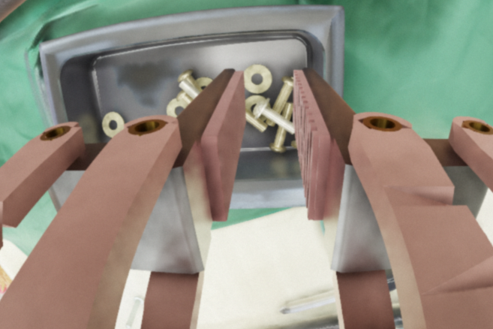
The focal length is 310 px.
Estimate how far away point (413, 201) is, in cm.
2.8
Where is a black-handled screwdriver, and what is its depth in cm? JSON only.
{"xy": [329, 297], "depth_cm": 25.3}
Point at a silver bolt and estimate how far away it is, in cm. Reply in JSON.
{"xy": [274, 117], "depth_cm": 17.6}
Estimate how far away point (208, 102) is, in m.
0.069
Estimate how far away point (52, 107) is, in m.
0.147
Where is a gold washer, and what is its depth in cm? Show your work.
Position in the image: (260, 89)
Edges: (256, 63), (259, 92)
Size in the image = √((259 - 256)² + (92 - 63)²) = 29 px
Actual size ≈ 1.7 cm
Distance = focal length × actual size / size in the image = 310 × 1.7 / 29 = 18.2 cm
